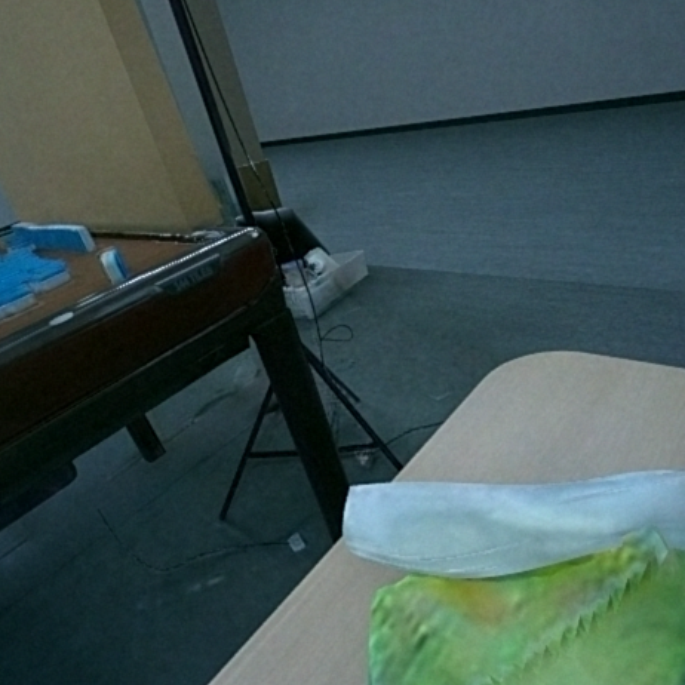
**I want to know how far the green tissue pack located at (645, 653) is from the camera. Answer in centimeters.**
15.7 cm.

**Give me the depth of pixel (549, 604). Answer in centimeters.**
16.3 cm.

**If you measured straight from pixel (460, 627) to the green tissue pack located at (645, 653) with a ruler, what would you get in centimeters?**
5.5 cm.

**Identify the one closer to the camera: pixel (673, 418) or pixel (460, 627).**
Pixel (460, 627).

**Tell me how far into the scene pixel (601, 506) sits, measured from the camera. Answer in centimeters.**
17.4 cm.

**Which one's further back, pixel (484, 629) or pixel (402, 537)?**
Pixel (402, 537).

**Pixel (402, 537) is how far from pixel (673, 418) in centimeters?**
22.9 cm.

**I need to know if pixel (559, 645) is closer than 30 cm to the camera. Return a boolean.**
True

